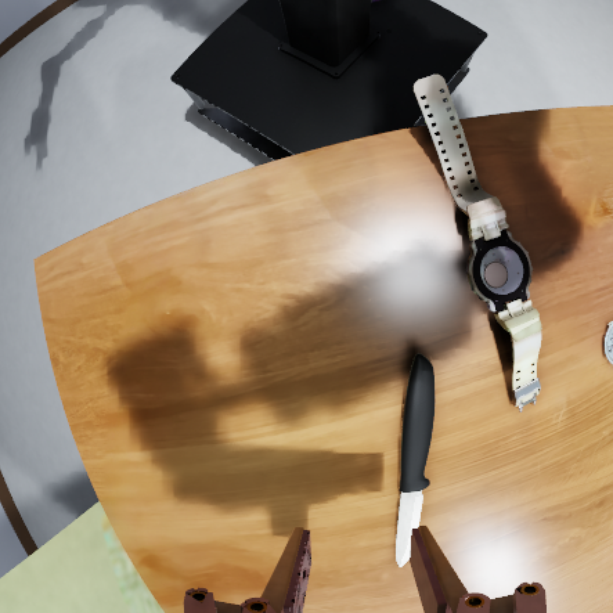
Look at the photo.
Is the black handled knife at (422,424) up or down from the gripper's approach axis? up
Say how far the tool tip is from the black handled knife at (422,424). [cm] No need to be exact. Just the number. 13
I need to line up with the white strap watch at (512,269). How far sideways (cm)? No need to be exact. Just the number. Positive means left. -12
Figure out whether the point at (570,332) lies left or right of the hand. right
